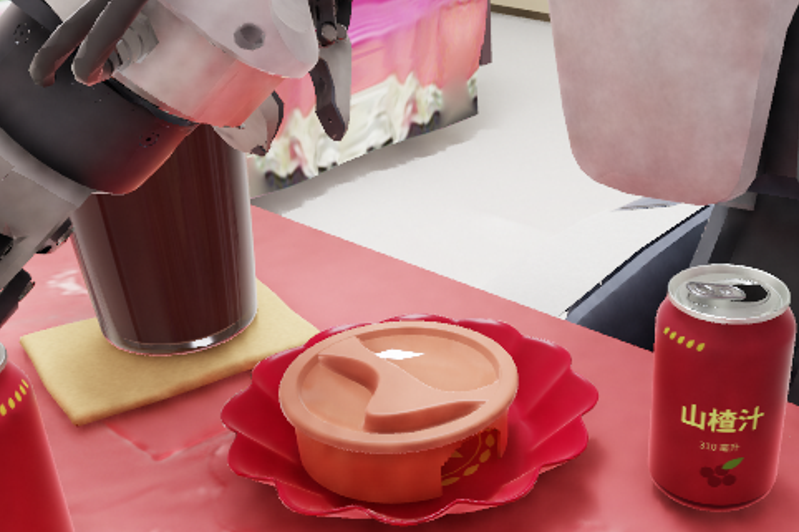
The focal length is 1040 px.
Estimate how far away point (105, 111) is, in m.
0.279
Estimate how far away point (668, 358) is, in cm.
49.5
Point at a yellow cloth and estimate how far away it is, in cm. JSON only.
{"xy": [78, 352], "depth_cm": 65.2}
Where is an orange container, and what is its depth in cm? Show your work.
Pixel: (446, 382)
Edges: (283, 412), (506, 412)
Apparent span = 506 − 283 = 223 px
Physical span ≈ 11.2 cm
Depth = focal length × physical span / apparent span = 1040 × 11.2 / 223 = 52.2 cm
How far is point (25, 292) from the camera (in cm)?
30.5
